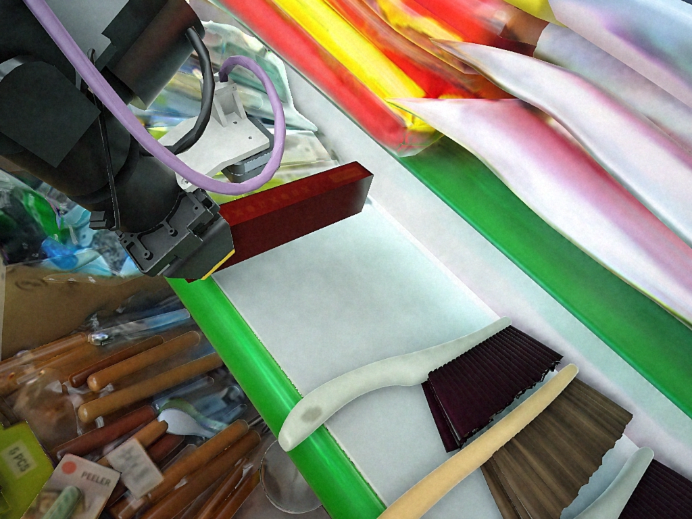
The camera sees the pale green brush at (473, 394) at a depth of 18.3 in.
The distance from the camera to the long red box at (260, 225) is 18.0 in.
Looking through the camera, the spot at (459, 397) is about 17.9 in away.
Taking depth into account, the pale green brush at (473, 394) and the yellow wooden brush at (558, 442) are 3.2 in apart.
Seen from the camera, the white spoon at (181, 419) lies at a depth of 27.1 in.
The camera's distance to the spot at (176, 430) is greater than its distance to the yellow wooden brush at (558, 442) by 9.1 in.
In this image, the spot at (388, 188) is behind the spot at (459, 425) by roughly 11.0 in.
